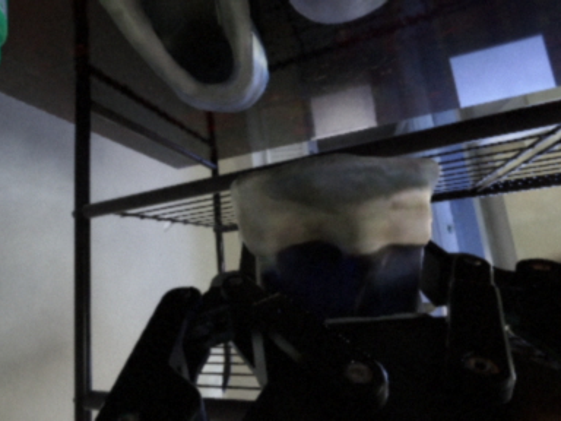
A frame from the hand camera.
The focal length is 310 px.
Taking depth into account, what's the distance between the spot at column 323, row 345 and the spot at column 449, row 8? ~332 millimeters
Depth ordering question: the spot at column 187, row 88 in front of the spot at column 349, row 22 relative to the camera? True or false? true
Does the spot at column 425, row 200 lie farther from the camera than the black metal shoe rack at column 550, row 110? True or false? false
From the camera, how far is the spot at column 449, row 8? ~289 millimeters
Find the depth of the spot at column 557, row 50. ~386 millimeters
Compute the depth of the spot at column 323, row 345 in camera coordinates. ~76 millimeters
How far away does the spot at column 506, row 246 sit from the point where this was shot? ~1164 millimeters
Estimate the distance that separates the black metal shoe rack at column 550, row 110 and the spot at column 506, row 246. ~1184 millimeters
